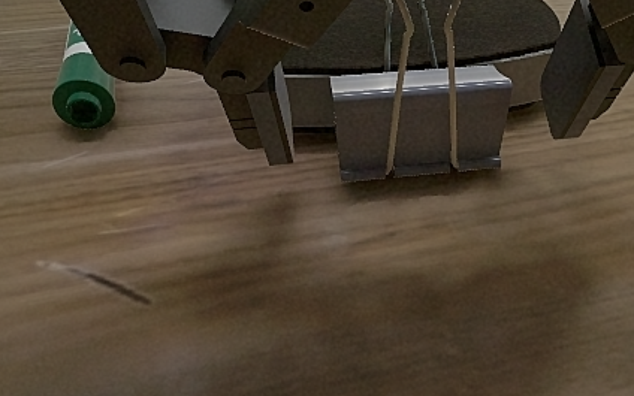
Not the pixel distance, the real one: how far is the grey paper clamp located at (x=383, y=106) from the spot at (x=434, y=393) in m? ~0.081 metres
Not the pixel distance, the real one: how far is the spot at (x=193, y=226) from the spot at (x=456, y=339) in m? ~0.084 metres
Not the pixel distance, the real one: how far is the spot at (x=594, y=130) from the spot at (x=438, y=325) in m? ~0.104 metres
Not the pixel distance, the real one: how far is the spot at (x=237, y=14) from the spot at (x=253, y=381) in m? ~0.078 metres
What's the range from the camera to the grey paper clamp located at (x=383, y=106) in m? Close to 0.172 metres.
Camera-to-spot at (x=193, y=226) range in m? Estimated at 0.183 metres.
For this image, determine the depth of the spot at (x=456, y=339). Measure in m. Looks like 0.141 metres.
